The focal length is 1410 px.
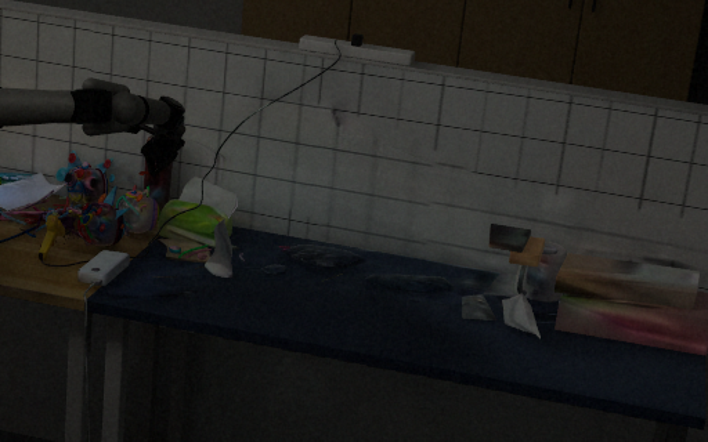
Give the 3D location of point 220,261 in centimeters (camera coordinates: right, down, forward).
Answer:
(-30.9, 9.4, 327.3)

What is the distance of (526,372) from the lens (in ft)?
9.668

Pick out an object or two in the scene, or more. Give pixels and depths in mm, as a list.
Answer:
- box (646, 285): 3144 mm
- white paper sheet (10, 194): 3581 mm

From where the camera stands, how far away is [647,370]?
301.6 cm

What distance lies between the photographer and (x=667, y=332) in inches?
122.94

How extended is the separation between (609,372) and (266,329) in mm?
732

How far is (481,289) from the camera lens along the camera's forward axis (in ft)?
11.043

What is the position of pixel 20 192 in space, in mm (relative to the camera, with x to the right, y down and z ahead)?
(-847, -72, 3586)

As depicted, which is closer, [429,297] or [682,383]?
[682,383]

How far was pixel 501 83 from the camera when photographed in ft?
10.941

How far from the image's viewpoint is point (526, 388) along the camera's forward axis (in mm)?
2893

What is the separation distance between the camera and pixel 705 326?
10.174 ft

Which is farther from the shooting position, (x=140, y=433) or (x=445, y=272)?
(x=140, y=433)

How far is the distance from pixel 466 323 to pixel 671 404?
19.91 inches

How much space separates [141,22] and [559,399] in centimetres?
144.2

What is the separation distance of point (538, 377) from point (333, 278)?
0.622m

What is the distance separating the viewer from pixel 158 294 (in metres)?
3.135

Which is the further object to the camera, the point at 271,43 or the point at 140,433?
the point at 140,433
